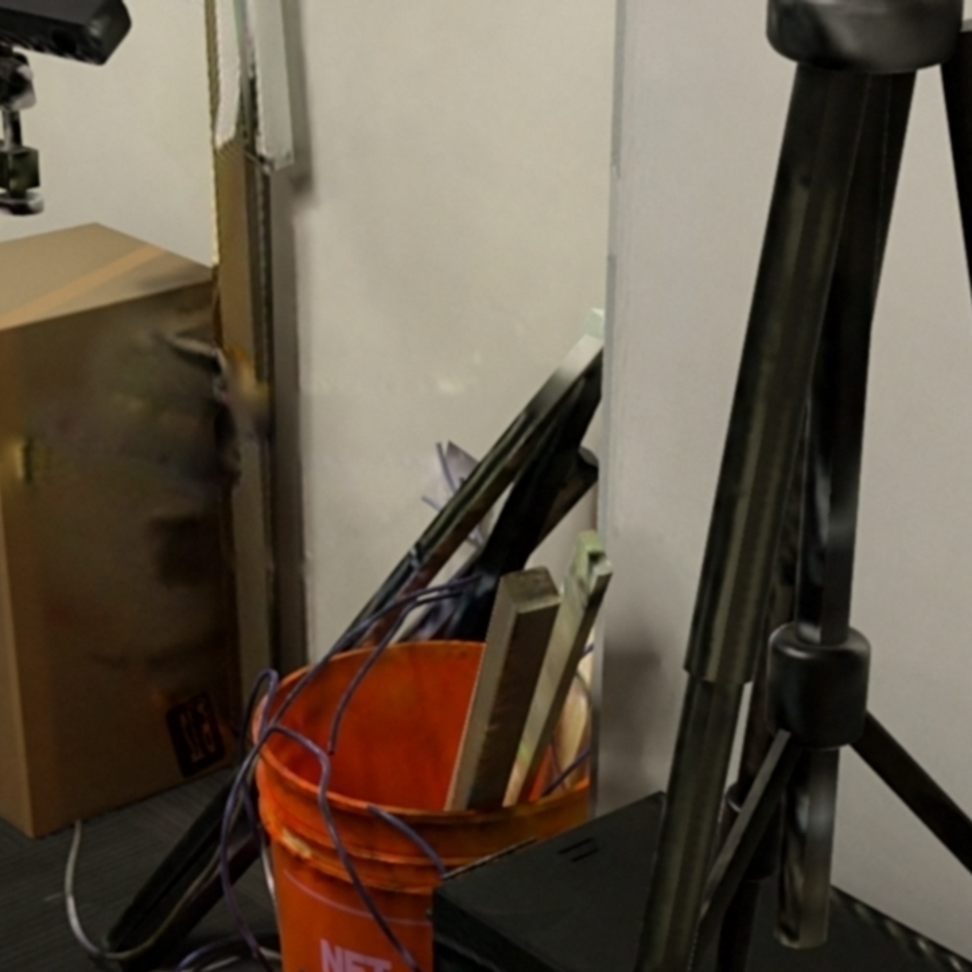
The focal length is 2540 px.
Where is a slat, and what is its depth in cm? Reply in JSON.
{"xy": [521, 637], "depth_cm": 175.1}
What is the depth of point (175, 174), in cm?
258.1
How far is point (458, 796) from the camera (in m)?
1.968
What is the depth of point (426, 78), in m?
2.251
